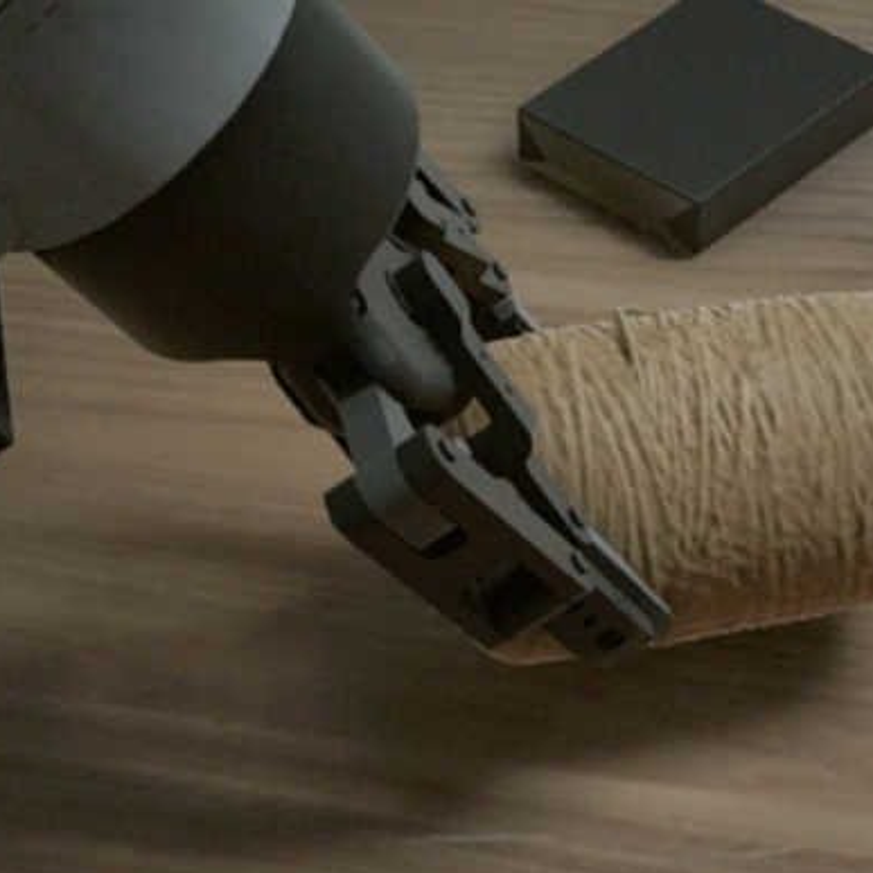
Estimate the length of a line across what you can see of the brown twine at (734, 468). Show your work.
Actual size ≈ 7.2 cm
Edge pixels: (706, 307), (763, 626)
Apparent size = √((763 − 706)² + (626 − 307)²) = 324 px
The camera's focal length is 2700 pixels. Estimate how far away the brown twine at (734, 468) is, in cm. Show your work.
Distance = focal length × actual size / apparent size = 2700 × 7.2 / 324 = 60.0 cm
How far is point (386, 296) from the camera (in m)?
0.529
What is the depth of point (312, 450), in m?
0.693
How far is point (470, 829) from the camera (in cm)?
60.3
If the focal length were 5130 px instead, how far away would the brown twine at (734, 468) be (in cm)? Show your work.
Distance = focal length × actual size / apparent size = 5130 × 7.2 / 324 = 114.0 cm
